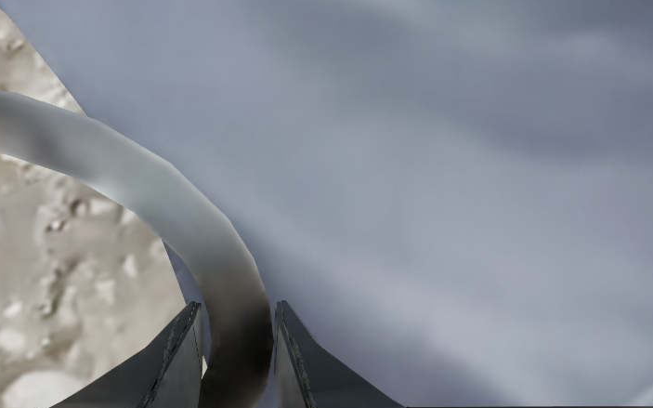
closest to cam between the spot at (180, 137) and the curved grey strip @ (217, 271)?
The curved grey strip @ (217, 271).
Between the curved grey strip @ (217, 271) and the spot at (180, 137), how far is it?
6.5 cm.
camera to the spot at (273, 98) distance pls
20.3 cm.
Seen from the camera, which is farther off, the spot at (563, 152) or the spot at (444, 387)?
The spot at (563, 152).
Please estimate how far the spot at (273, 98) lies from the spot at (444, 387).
11.2 cm.
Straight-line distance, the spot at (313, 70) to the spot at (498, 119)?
6.9 cm.
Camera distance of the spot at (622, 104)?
22.6 cm.
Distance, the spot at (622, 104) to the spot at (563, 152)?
3.0 cm.
